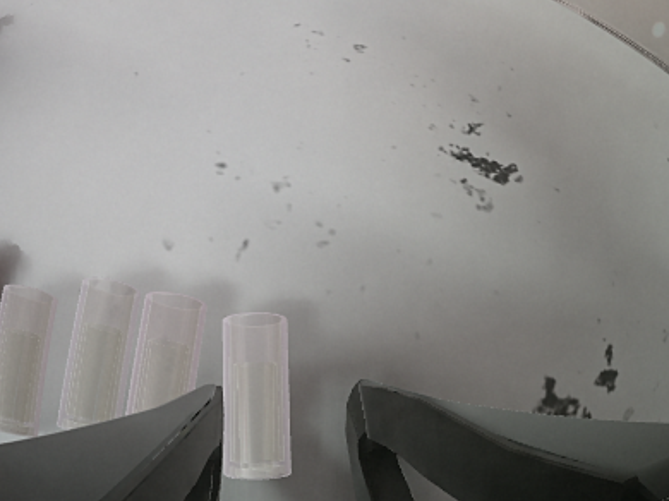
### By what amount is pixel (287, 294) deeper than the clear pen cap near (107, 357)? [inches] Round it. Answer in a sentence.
The depth of pixel (287, 294) exceeds that of the clear pen cap near (107, 357) by 1 in.

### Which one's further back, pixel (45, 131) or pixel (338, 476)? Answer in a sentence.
Of the two, pixel (45, 131) and pixel (338, 476), the farther is pixel (45, 131).

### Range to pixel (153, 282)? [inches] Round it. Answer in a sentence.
Measured from the camera, pixel (153, 282) is 4 in away.

